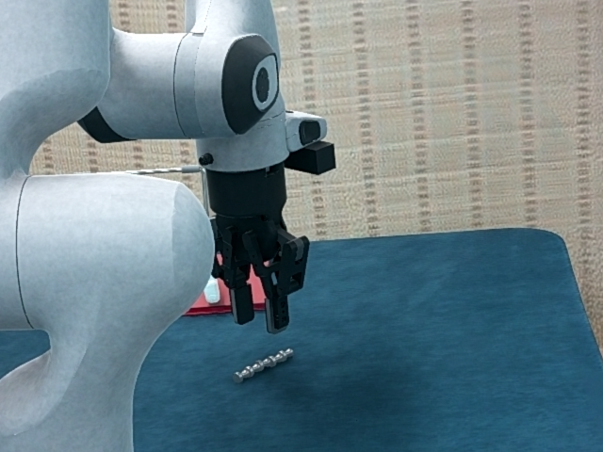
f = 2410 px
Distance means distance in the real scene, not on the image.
(1) distance the point at [131, 283] and the point at [292, 306]
No need to be exact.
Solution: roughly 0.9 m
(2) camera to the point at [292, 306] distance pls
No need to be exact.
Solution: roughly 2.5 m
(3) What is the Euclidean distance between the point at [10, 79] and the point at [251, 223]? No need to be exact.
Solution: roughly 0.6 m
(4) Camera distance of the point at [569, 134]? No need to be exact.
Solution: roughly 2.9 m
(5) From where this photo was taken, how far away is the point at [131, 283]? No need to be exact.
Solution: roughly 1.7 m
